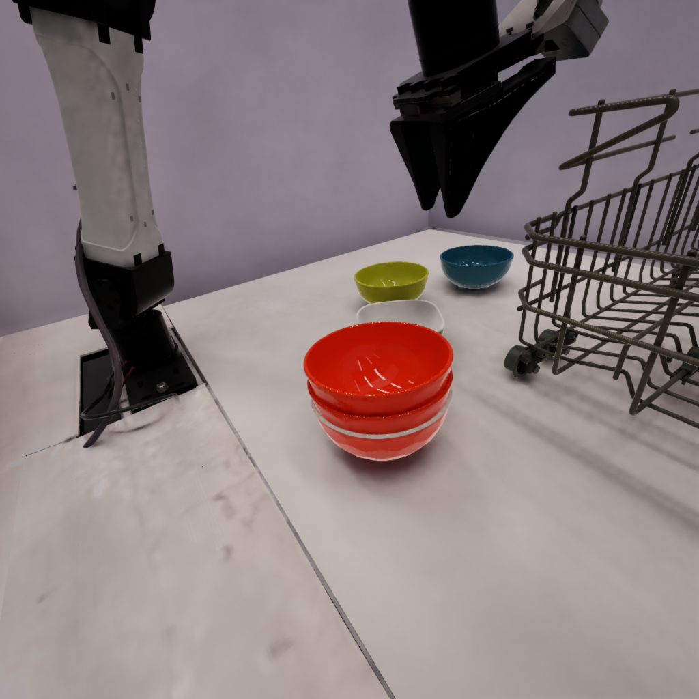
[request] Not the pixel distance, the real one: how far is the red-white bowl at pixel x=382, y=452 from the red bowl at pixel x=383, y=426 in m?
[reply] 0.027
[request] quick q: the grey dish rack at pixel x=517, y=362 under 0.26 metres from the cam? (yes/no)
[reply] No.
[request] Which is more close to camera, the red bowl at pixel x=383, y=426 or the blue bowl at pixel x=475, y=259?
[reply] red bowl
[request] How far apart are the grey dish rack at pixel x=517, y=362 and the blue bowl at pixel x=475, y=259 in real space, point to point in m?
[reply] 0.329
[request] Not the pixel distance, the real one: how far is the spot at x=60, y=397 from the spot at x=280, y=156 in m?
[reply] 0.592
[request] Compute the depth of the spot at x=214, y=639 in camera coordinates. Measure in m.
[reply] 0.199
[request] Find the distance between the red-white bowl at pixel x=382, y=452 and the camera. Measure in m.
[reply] 0.257
